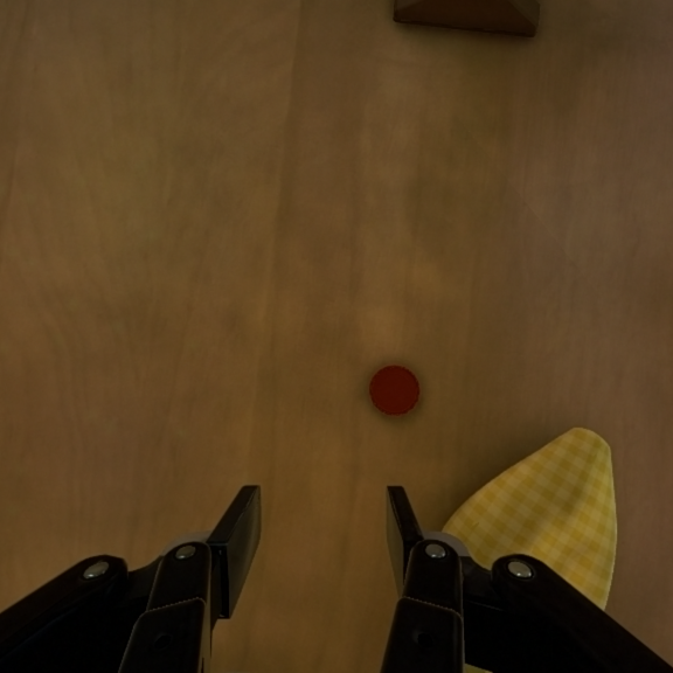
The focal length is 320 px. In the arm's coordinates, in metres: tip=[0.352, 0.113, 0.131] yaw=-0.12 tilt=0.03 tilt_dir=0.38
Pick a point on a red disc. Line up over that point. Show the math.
Red disc: at (389, 384)
Spot straight below the gripper: (328, 445)
Offset right in the picture ~ 0.039 m
Offset up in the picture ~ 0.039 m
Picture right, in the arm's axes = (cos(yaw), sin(yaw)) = (cos(-0.12), sin(-0.12)) = (0.993, -0.120)
Picture up, in the arm's axes = (-sin(yaw), cos(yaw)) = (0.120, 0.993)
Move = offset right * picture right + offset up * picture up = 0.039 * (0.993, -0.120) + 0.039 * (0.120, 0.993) = (0.043, 0.034) m
New position = tip + move = (0.352, 0.113) + (0.043, 0.034) = (0.395, 0.147) m
Distance to move = sqrt(0.043**2 + 0.034**2) = 0.055 m
Lined up already (within 0.02 m)? 0.055 >= 0.02, so no
